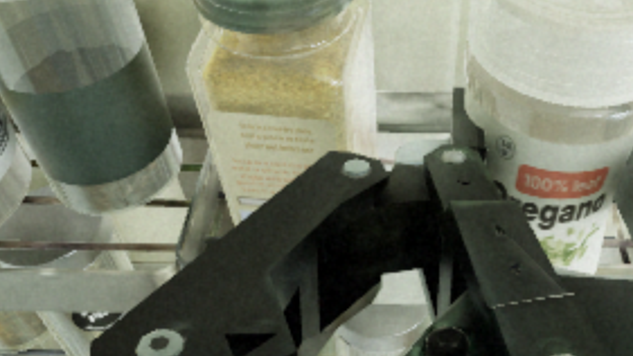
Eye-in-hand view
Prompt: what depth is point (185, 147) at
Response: around 31.0 cm

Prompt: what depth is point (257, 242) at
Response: around 10.2 cm

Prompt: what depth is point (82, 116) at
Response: around 22.7 cm

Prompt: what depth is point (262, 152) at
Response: around 19.9 cm

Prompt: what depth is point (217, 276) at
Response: around 9.6 cm

